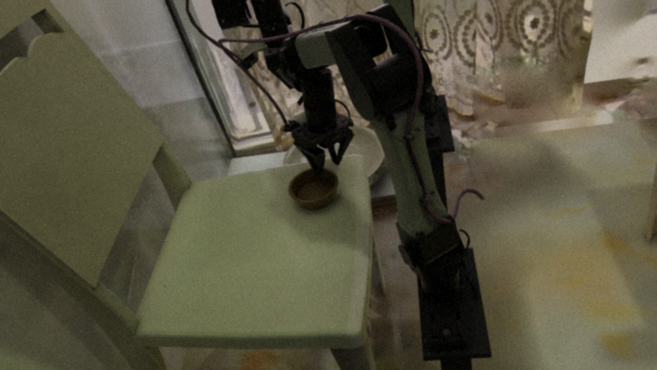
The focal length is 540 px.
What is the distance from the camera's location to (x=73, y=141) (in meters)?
0.863

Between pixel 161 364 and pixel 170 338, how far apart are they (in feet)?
0.421

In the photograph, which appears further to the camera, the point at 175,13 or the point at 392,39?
the point at 175,13

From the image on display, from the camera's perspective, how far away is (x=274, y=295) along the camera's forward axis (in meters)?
0.897

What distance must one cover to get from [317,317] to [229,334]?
0.477 feet

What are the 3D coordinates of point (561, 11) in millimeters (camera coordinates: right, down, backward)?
(604, -449, -1389)

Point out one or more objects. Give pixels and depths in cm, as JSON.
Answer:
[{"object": "chair", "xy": [257, 235], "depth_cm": 100.9}, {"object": "bowl", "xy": [324, 190], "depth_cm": 105.6}]

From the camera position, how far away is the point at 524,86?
5.243ft

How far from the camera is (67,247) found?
31.24 inches

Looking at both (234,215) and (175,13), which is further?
(175,13)

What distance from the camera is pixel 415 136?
2.326ft

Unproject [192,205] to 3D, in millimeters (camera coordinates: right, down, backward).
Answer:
(-281, 43, -1111)

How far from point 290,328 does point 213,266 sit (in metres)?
0.213

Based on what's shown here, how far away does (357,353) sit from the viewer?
863 mm

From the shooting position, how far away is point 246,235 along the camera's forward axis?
1.015 m

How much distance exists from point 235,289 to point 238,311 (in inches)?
1.89

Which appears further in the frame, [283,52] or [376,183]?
[376,183]

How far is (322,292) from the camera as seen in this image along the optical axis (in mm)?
880
